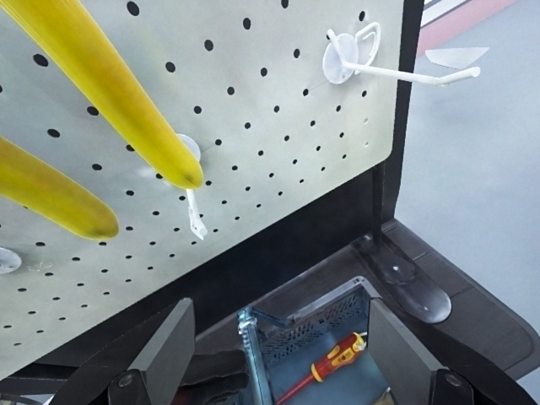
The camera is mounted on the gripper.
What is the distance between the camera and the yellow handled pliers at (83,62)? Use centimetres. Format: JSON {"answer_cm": 4.4}
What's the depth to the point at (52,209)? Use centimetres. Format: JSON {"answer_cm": 6.0}
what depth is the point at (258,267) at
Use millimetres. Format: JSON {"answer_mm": 395}
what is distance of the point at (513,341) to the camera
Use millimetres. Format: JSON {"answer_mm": 285}
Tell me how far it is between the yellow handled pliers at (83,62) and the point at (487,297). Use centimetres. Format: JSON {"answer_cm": 53.1}
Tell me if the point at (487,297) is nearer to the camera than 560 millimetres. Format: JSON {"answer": true}
